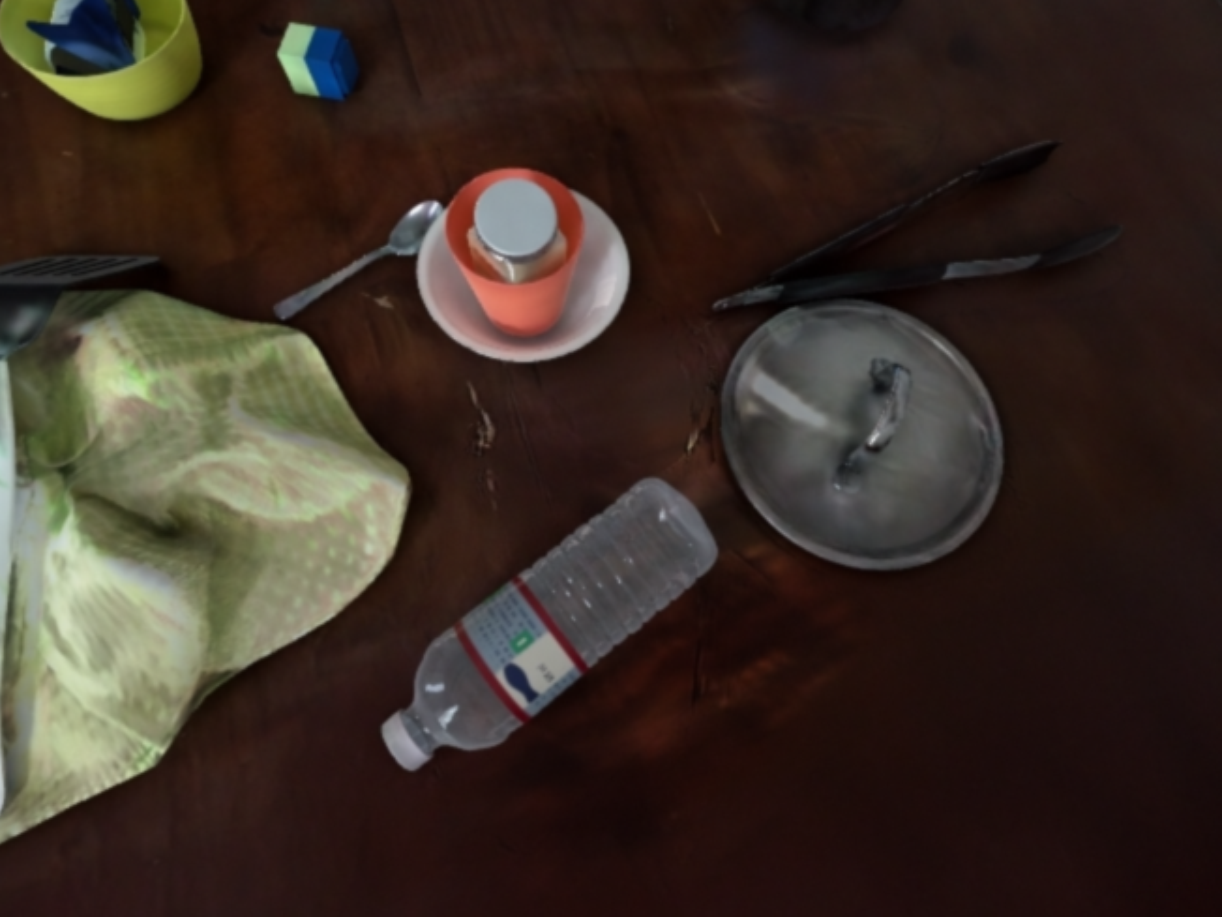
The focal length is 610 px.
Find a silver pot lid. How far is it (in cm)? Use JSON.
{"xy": [834, 447], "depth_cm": 40.1}
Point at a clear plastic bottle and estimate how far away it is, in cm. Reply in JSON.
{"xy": [610, 586], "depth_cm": 31.2}
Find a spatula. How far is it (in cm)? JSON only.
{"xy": [23, 299], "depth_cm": 33.9}
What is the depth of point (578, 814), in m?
0.338
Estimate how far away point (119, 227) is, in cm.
42.8
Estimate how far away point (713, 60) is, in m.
0.512
